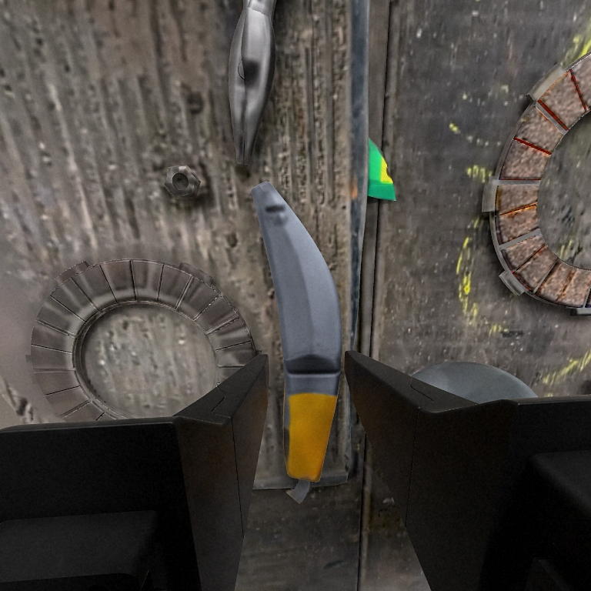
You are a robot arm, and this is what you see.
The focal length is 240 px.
Estimate the distance between the camera and the small nut at pixel <171, 172>. (in cm)

About 8.9 cm.

Checking: how far is the point at <358, 215> from my camera right now in cm?

About 9.9 cm.

Where along the depth axis is the utility knife at pixel <316, 304>, counting from the camera in cm?

About 9.3 cm.

